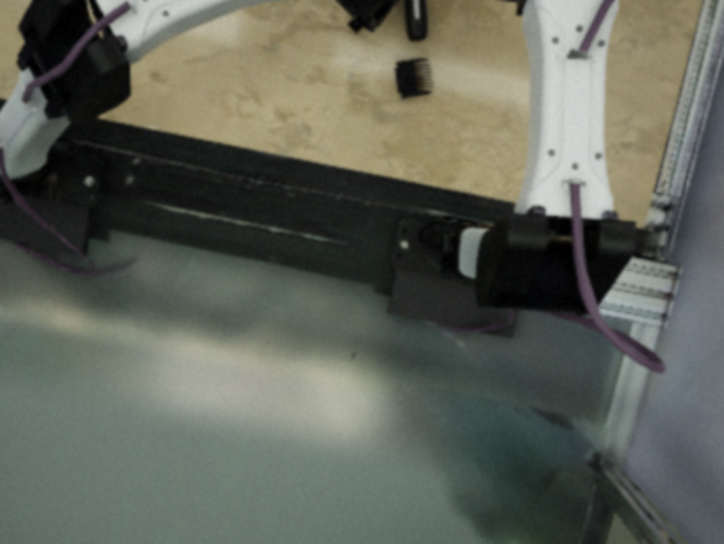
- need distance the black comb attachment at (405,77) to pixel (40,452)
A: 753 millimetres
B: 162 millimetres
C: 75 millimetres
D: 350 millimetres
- A
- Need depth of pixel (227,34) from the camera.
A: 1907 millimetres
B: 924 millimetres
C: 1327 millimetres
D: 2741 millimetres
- B
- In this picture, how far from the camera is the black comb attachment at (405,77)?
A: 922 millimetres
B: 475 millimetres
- A
